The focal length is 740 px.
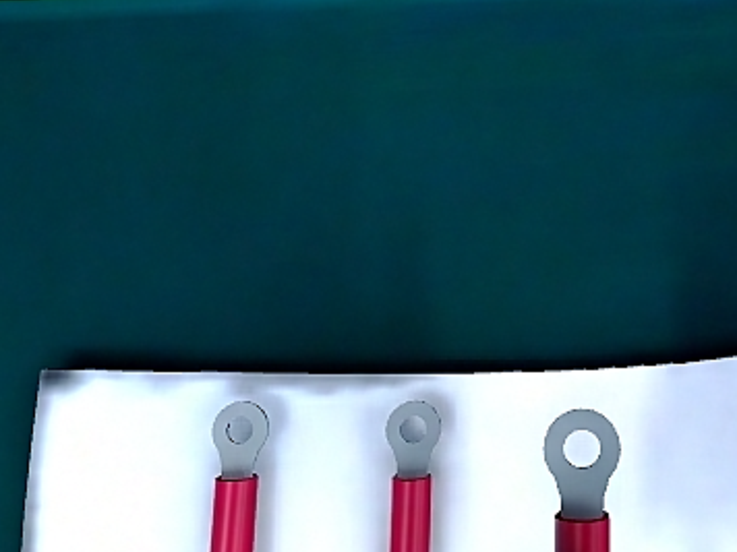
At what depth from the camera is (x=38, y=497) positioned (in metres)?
0.174

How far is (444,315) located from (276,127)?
0.184 ft

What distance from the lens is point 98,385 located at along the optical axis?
0.173 metres

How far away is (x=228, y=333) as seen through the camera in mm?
172

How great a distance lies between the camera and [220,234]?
17.4cm

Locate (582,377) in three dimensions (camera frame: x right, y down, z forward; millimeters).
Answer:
(45, 21, 146)

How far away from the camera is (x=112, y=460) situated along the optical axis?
17.1cm

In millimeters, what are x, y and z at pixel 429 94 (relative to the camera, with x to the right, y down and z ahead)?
(15, -41, 163)

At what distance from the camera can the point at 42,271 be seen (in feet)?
0.604

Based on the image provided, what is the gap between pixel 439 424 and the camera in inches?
5.88

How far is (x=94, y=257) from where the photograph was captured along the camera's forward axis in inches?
7.13

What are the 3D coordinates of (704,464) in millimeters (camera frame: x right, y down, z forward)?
(67, 38, 138)

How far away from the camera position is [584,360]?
0.151m
